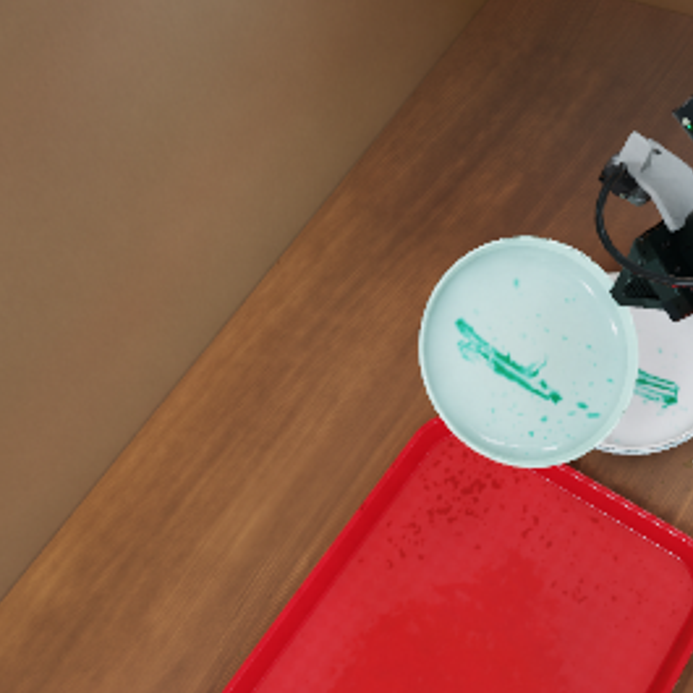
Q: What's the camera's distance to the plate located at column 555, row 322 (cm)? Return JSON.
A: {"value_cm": 77.1}
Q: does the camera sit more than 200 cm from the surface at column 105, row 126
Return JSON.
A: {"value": false}
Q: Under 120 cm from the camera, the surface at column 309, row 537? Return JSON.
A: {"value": true}
